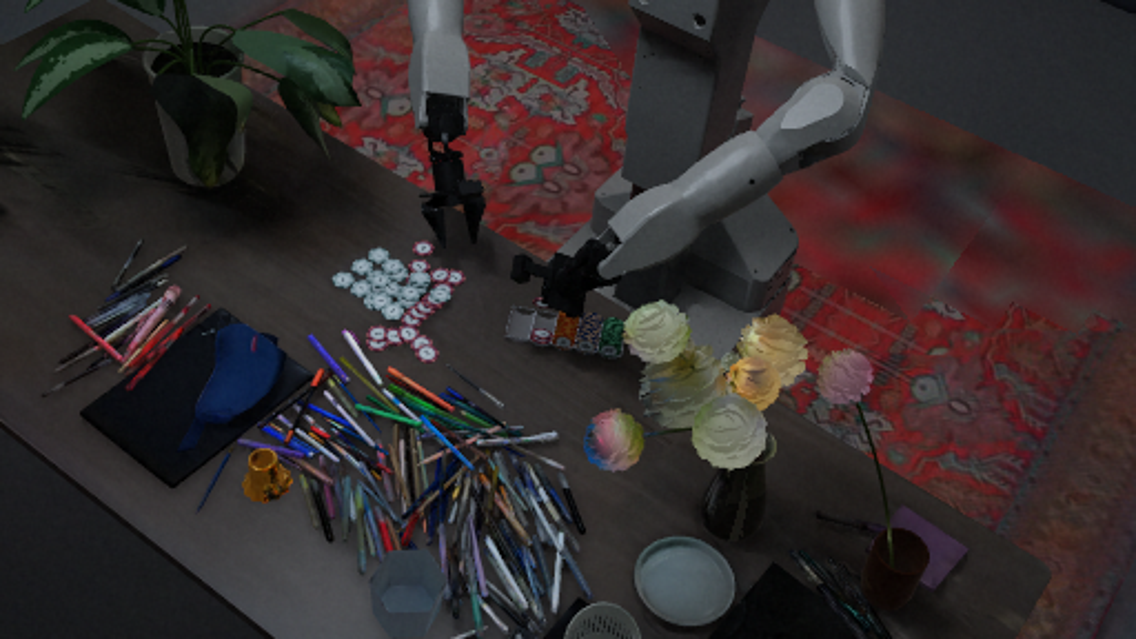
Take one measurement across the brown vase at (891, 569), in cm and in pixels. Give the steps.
True span ≈ 12.9 cm
Edges: (874, 605), (911, 531)
Span in pixels = √((911 − 874)² + (605 − 531)²) = 83 px
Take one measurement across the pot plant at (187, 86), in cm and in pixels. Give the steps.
True span ≈ 29.0 cm
Edges: (180, 179), (192, 26)
Span in pixels = √((192 − 180)² + (179 − 26)²) = 153 px
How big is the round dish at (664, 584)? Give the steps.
True span ≈ 15.5 cm
Edges: (634, 581), (734, 581)
Span in pixels = 734 − 634 = 100 px
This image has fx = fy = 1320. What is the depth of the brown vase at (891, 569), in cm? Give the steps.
Distance from the camera = focal length × true span ÷ span in pixels = 1320 × 12.9 ÷ 83 = 205.2 cm
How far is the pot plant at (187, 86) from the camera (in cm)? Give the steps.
Distance from the camera = focal length × true span ÷ span in pixels = 1320 × 29.0 ÷ 153 = 250.2 cm
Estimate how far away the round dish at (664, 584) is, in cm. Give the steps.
Distance from the camera = focal length × true span ÷ span in pixels = 1320 × 15.5 ÷ 100 = 204.6 cm
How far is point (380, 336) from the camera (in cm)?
231.7
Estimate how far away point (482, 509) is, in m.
2.076
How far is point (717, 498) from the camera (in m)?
2.053
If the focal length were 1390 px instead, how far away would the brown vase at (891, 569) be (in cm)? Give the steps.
Distance from the camera = focal length × true span ÷ span in pixels = 1390 × 12.9 ÷ 83 = 216.0 cm
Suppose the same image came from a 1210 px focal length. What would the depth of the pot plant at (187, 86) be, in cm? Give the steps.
Distance from the camera = focal length × true span ÷ span in pixels = 1210 × 29.0 ÷ 153 = 229.3 cm
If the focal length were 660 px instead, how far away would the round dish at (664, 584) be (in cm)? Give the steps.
Distance from the camera = focal length × true span ÷ span in pixels = 660 × 15.5 ÷ 100 = 102.3 cm
